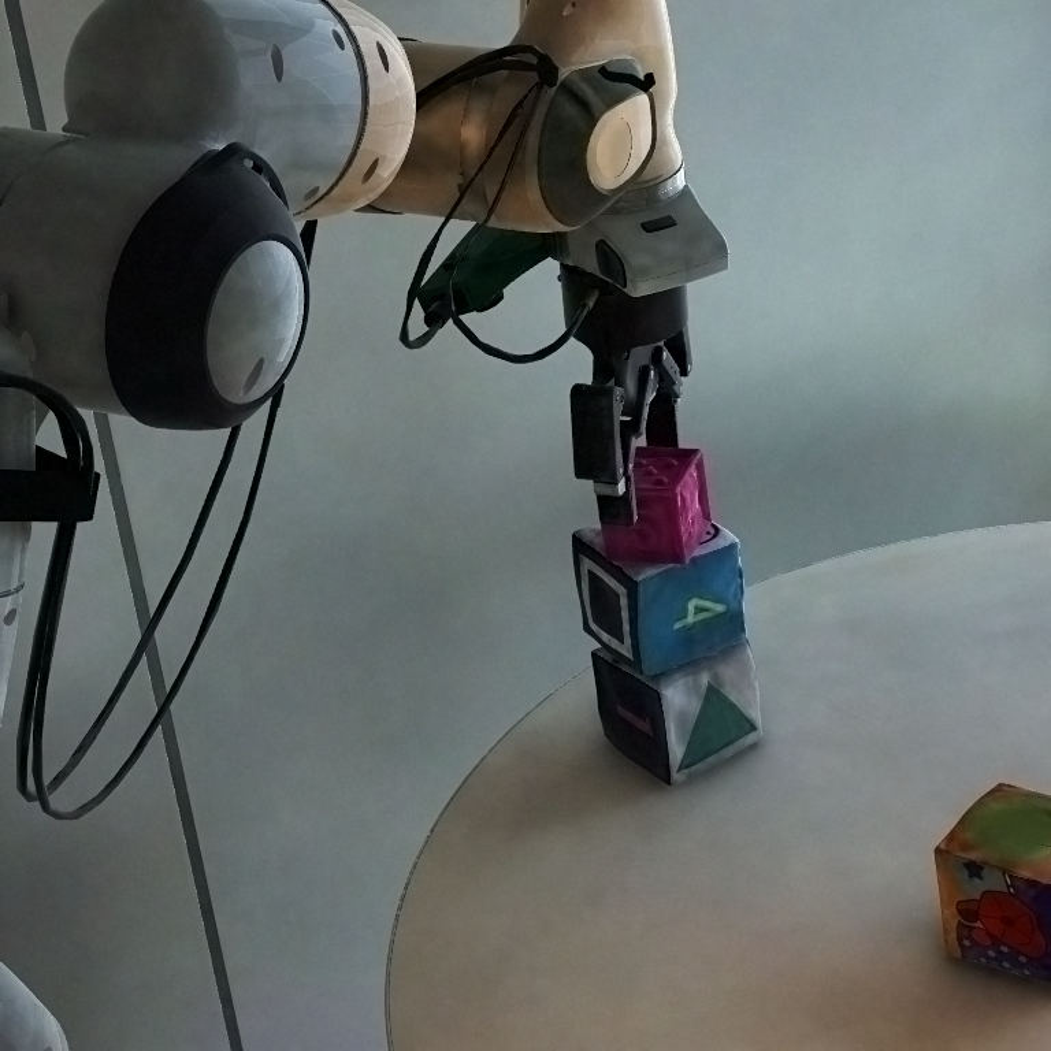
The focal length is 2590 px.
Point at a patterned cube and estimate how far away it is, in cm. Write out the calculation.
Location: (704, 611)
Edge pixels: (580, 604), (744, 584)
Apparent size = sqrt((744 - 580)^2 + (604 - 584)^2) = 165 px
Physical size: about 11.0 cm
Distance = focal length * physical size / apparent size = 2590 * 11.0 / 165 = 172.7 cm
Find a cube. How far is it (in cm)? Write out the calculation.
Location: (667, 716)
Edge pixels: (600, 719), (759, 706)
Apparent size = sqrt((759 - 600)^2 + (719 - 706)^2) = 160 px
Physical size: about 10.6 cm
Distance = focal length * physical size / apparent size = 2590 * 10.6 / 160 = 171.6 cm
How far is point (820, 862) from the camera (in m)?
1.599
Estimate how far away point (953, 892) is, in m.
1.476
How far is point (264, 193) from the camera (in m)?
1.062
